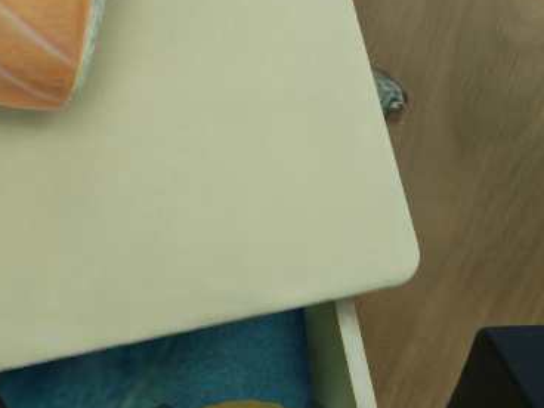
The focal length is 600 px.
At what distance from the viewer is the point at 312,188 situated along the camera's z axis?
0.514 ft

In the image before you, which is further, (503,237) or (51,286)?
(503,237)

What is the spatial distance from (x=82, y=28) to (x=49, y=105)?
21mm

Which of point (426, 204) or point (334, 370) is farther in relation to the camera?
point (426, 204)

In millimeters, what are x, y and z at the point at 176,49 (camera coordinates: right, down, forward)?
(-26, -41, 156)

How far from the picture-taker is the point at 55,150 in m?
0.146

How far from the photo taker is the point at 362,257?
156mm

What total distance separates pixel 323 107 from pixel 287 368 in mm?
89

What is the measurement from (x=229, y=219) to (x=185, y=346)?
0.061 m

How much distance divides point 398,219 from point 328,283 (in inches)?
1.01

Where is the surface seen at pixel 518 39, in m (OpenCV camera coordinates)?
(0.124, -0.083, 0.299)

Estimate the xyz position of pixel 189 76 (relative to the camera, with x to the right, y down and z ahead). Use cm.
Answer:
(-2.2, -3.4, 15.6)

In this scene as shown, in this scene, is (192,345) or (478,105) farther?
(478,105)

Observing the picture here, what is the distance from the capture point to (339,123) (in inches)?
6.36

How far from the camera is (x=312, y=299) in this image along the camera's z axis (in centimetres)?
15.2

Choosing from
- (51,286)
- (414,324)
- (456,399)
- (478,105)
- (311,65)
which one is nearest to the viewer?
(456,399)

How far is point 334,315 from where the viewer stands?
170 mm

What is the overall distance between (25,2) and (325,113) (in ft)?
0.262

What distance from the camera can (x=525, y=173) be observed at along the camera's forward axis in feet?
0.938

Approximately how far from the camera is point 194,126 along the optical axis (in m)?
0.154

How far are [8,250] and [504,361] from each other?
12.1cm

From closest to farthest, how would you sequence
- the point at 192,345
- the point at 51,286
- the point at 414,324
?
1. the point at 51,286
2. the point at 192,345
3. the point at 414,324

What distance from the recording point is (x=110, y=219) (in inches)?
5.72
